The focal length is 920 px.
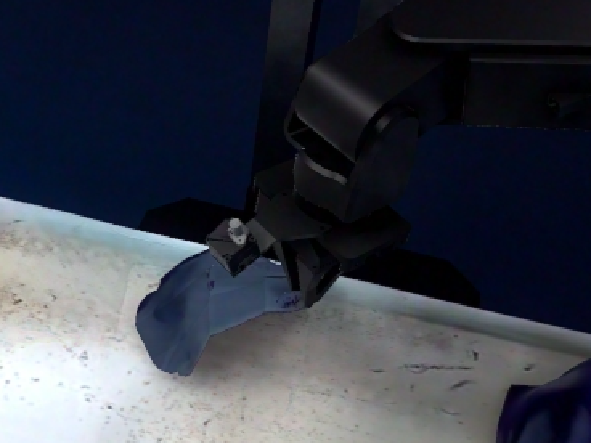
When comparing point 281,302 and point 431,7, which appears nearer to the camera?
point 431,7

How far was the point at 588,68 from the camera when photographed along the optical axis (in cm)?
57.3

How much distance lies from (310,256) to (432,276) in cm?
100.9

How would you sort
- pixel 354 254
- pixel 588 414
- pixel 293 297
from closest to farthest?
1. pixel 354 254
2. pixel 293 297
3. pixel 588 414

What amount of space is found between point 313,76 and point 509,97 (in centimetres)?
12.4

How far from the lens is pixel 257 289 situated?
0.740 meters

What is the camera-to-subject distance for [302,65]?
1.056 m

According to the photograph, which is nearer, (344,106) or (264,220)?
(344,106)

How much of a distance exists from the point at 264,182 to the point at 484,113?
6.18 inches

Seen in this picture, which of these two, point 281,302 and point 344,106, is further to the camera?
point 281,302

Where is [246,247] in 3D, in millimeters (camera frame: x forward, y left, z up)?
(593, 32, -17)

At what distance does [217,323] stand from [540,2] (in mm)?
337

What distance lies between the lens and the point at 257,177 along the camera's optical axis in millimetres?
663

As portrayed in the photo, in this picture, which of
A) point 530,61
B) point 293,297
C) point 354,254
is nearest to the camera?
point 530,61

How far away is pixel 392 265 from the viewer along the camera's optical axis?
163.2 cm

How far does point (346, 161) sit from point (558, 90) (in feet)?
0.448

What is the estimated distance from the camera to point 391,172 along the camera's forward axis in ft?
1.992

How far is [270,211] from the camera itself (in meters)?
0.633

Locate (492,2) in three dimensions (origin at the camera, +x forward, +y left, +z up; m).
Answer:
(0.594, -0.122, 0.137)

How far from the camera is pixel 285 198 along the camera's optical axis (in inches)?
25.44

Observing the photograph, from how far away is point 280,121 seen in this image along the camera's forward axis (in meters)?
1.114

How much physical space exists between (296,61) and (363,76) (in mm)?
483

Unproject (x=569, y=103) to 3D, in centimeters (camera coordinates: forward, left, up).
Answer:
(58.7, -16.7, 7.2)
